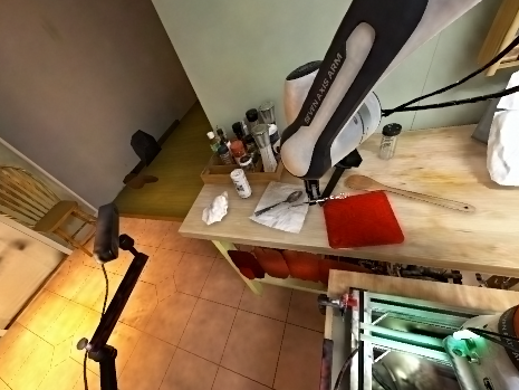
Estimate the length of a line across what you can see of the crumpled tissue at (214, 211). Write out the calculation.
Physical span ≈ 12.5 cm
Edges: (206, 222), (227, 198)
Apparent span = sqrt((227 - 206)^2 + (222 - 198)^2) = 32 px
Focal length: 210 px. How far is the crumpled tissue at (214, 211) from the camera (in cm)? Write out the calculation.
Distance = focal length * physical span / apparent span = 210 * 12.5 / 32 = 82.0 cm
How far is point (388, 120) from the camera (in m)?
0.77
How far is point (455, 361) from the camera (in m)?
0.39
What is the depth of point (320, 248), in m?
0.61
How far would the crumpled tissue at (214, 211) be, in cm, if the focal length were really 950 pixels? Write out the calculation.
Distance = focal length * physical span / apparent span = 950 * 12.5 / 32 = 371.1 cm
